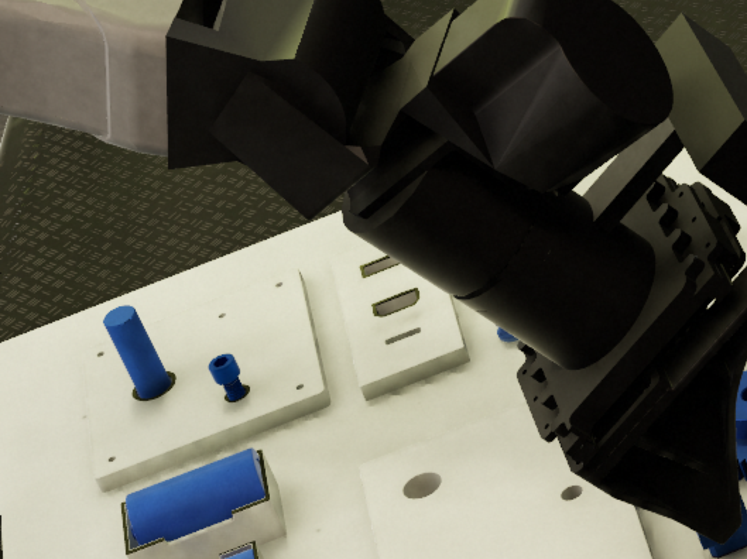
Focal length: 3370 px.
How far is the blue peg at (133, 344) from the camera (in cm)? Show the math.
Physical span ≈ 4.5 cm
Opposite edges: (115, 307), (158, 395)
Span in pixels = √((158 - 115)² + (395 - 307)²) = 98 px
Distance = focal length × physical span / span in pixels = 3370 × 4.5 / 98 = 154.7 cm
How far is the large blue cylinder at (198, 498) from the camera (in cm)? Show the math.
Physical span ≈ 5.9 cm
Opposite edges: (130, 525), (261, 475)
Span in pixels = √((261 - 130)² + (525 - 475)²) = 140 px
Distance = focal length × physical span / span in pixels = 3370 × 5.9 / 140 = 142.0 cm
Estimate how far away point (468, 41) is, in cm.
115.9
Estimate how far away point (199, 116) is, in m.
1.176
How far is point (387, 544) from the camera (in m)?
1.381
